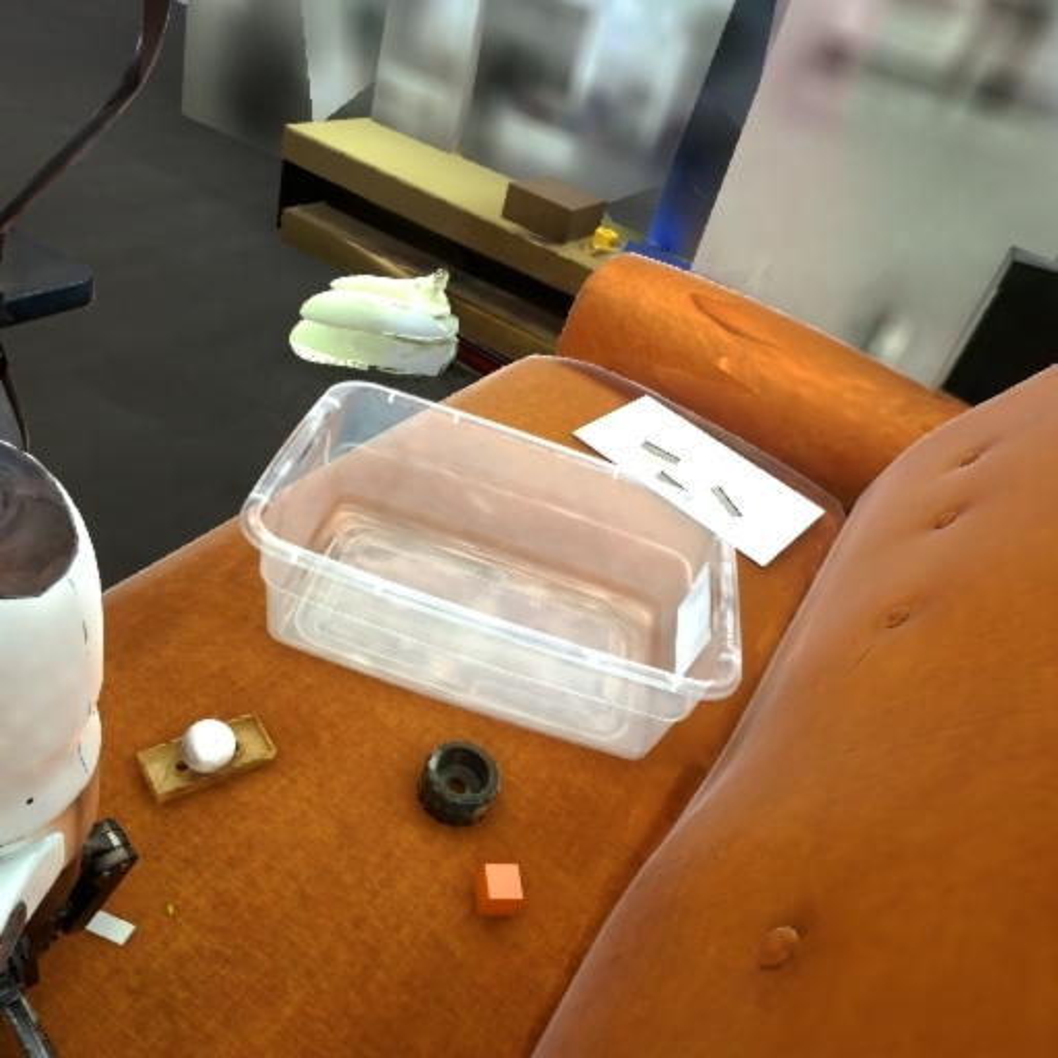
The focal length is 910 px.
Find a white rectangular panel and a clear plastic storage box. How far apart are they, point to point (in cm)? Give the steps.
White rectangular panel: pixel (631, 422), depth ≈ 123.5 cm
Clear plastic storage box: pixel (544, 544), depth ≈ 92.0 cm
Difference across the image ≈ 20.3 cm
Depth difference = 123.5 - 92.0 = 31.5 cm
Total distance = √(difference across the image² + depth difference²) = √(20.3² + 31.5²) = 37.5 cm
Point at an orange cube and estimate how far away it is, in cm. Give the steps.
Position in the image: (501, 899)
Opposite edges: (498, 863), (498, 915)
Size in the image = 915 - 863 = 52 px
Real size ≈ 3.5 cm
Distance from the camera = focal length × real size / size in the image = 910 × 3.5 / 52 = 61.2 cm
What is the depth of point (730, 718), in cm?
88.5
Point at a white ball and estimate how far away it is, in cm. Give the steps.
Position in the image: (215, 751)
Opposite edges: (208, 719), (208, 772)
Size in the image = 772 - 719 = 53 px
Real size ≈ 3.7 cm
Distance from the camera = focal length × real size / size in the image = 910 × 3.7 / 53 = 63.5 cm
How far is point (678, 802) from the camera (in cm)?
78.3
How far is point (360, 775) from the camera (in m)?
0.690
